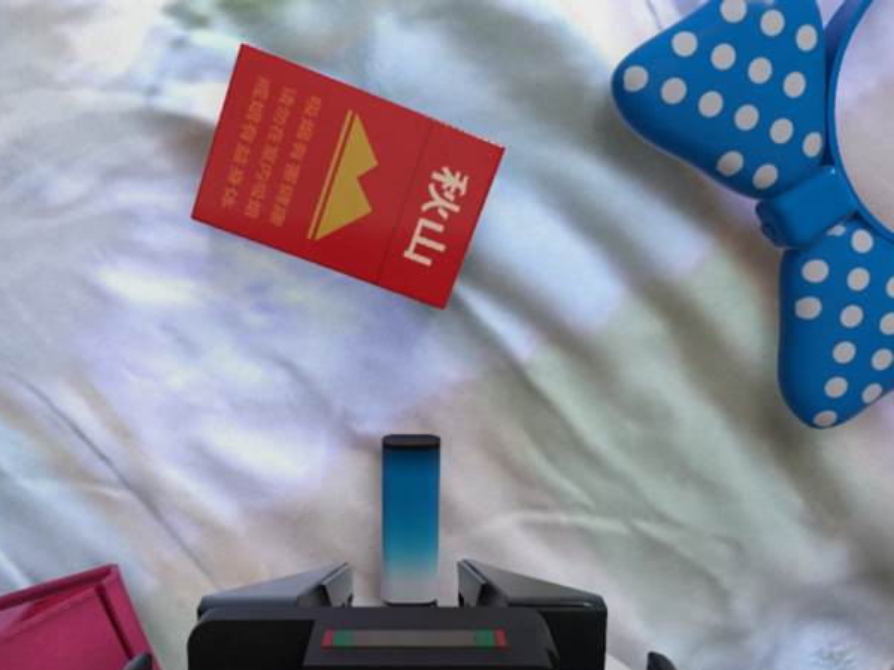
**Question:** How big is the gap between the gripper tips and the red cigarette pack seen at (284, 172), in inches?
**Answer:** Around 5.4 inches.

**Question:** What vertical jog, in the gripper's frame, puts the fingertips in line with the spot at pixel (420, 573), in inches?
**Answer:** 0.5 inches down.

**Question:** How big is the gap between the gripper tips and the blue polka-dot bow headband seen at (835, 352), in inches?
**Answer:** Around 6.6 inches.

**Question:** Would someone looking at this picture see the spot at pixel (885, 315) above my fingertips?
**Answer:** Yes.

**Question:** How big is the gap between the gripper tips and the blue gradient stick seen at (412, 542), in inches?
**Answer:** Around 1.3 inches.

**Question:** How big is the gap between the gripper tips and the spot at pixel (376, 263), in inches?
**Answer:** Around 4.1 inches.

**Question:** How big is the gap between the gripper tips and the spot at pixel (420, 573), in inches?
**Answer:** Around 1.5 inches.

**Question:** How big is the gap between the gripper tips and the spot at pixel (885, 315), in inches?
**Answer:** Around 7.4 inches.

